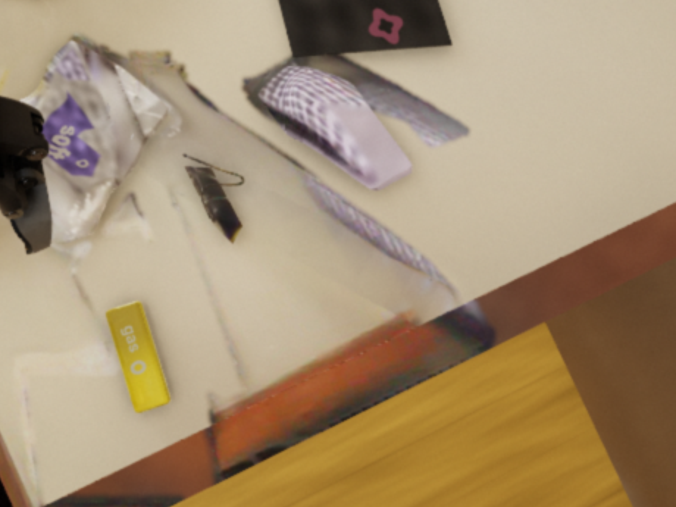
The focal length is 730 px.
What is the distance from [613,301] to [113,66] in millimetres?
779

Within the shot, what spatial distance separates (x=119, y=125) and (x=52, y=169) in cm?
4.7

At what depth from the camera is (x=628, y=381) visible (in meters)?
1.059

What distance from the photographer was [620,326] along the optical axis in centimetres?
101.0

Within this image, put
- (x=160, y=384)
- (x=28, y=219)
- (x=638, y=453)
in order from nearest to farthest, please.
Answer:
1. (x=28, y=219)
2. (x=160, y=384)
3. (x=638, y=453)

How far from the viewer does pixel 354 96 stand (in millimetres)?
447

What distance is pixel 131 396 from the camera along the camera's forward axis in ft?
1.350

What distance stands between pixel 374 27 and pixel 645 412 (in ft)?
2.648

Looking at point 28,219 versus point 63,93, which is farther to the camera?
point 63,93

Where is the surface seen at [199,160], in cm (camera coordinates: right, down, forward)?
(-8.2, -5.5, 42.6)

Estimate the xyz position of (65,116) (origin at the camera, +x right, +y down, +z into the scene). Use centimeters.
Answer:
(-16.1, -8.1, 42.3)

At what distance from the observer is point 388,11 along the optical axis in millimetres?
457

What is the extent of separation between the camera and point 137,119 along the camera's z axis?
0.428 meters

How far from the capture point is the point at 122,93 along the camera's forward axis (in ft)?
1.401

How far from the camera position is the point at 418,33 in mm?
458

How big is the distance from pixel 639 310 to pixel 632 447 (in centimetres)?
29.9
